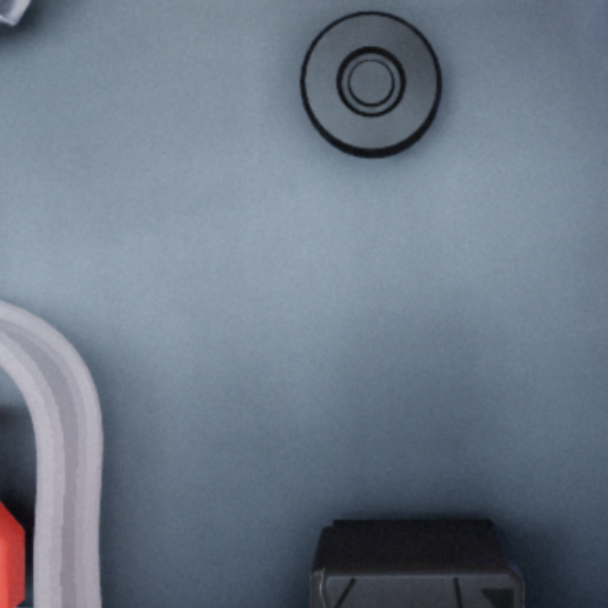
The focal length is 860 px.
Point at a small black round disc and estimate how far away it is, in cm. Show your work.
Position in the image: (368, 82)
Edge pixels: (371, 12), (371, 158)
Size in pixels = 158 - 12 = 146 px
Physical size: about 2.0 cm
Depth = focal length * physical size / size in pixels = 860 * 2.0 / 146 = 11.8 cm
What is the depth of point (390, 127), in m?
0.12
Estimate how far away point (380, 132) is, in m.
0.12
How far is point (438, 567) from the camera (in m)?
0.11
